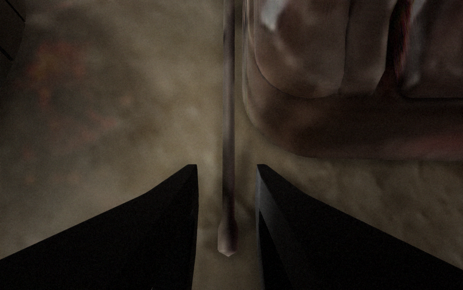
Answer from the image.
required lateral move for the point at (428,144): right
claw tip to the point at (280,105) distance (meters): 0.03
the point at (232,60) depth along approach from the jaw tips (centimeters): 3
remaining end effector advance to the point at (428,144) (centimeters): 1
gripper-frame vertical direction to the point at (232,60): up
